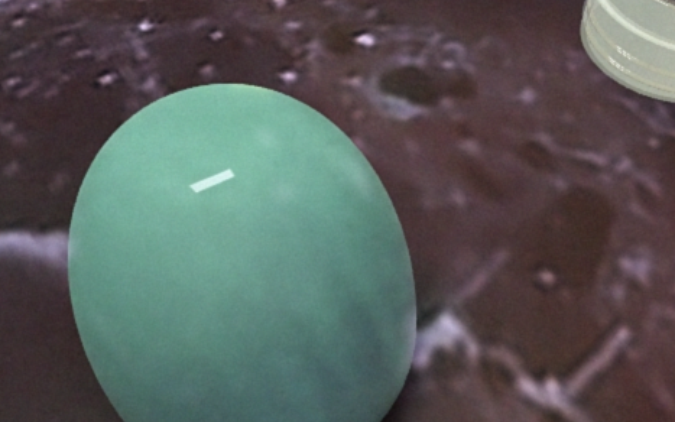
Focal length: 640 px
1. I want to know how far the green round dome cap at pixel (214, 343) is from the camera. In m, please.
0.08
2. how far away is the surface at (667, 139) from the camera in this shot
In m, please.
0.15
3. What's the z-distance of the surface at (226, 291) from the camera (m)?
0.08
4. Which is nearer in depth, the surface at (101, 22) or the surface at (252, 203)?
surface at (252, 203)
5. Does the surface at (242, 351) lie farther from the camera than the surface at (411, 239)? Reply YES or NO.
NO
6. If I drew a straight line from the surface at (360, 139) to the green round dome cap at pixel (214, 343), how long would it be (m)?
0.08
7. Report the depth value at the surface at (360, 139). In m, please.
0.16
